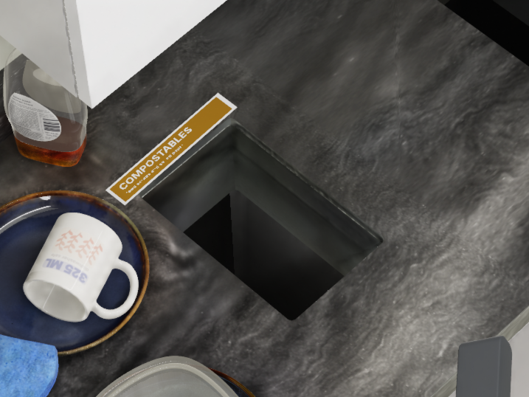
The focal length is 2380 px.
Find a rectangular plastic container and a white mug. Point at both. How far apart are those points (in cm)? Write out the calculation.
Rectangular plastic container: pixel (181, 377), depth ≈ 258.9 cm
White mug: pixel (83, 245), depth ≈ 264.0 cm
Gap in the image plane ≈ 18.0 cm
Depth gap = 264.0 - 258.9 = 5.1 cm
Straight-line distance = √(gap in the image plane² + depth gap²) = √(18.0² + 5.1²) = 18.7 cm
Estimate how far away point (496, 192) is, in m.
2.75
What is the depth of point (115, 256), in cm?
267.1
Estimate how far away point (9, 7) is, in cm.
227.2
